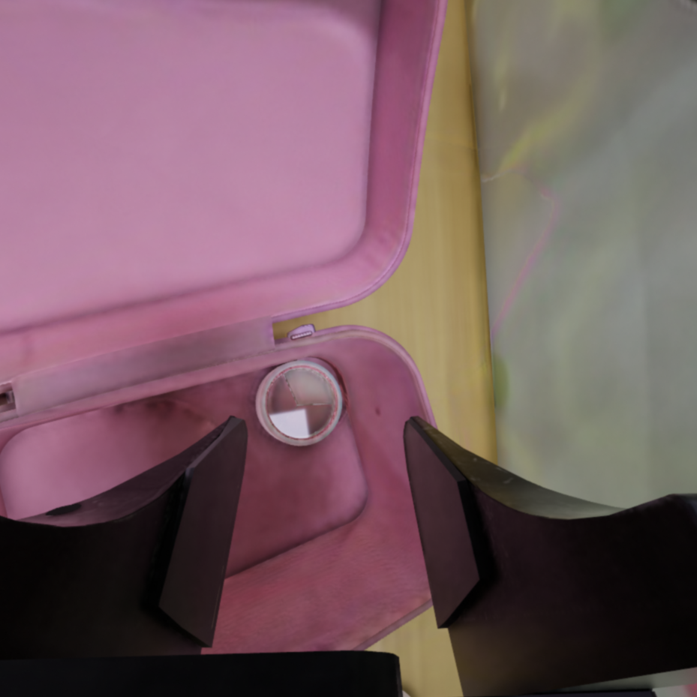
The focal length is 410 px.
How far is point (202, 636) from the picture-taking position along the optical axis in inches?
3.91

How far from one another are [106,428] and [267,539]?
4.21 inches

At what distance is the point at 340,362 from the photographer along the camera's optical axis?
0.238 metres

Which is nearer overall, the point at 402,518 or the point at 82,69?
the point at 82,69

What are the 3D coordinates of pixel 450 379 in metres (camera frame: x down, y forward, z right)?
(0.023, 0.295, 0.073)

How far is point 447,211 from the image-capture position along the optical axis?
313 mm

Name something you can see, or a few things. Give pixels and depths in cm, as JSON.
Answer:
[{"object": "small round jar", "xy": [299, 415], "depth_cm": 22.8}]

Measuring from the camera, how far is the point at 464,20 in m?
0.343

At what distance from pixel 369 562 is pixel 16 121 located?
216 mm

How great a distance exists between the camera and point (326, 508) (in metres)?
0.245

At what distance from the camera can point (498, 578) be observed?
0.077m

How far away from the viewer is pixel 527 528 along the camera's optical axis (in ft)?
0.213

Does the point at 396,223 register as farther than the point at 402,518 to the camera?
No

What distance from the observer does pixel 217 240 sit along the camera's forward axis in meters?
0.154

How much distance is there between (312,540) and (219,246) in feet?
0.580

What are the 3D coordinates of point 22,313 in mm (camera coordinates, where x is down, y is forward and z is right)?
(-12, 138, -113)

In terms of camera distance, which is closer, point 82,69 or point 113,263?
point 82,69

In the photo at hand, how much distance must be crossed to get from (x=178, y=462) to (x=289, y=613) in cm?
11.9
